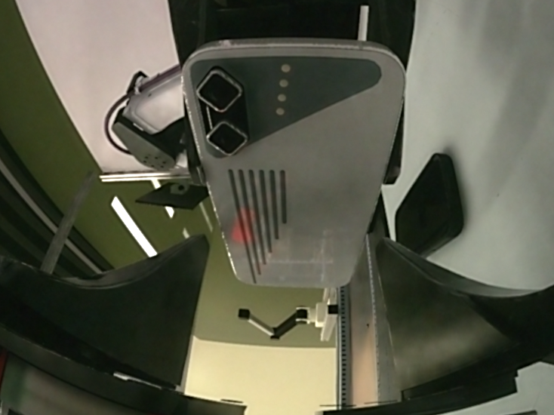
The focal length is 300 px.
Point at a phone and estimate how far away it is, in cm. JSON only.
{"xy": [274, 115], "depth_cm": 9.3}
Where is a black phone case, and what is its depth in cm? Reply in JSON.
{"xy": [456, 229], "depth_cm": 19.8}
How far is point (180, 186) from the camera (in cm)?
101.1
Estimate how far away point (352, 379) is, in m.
0.653
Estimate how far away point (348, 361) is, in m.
0.705
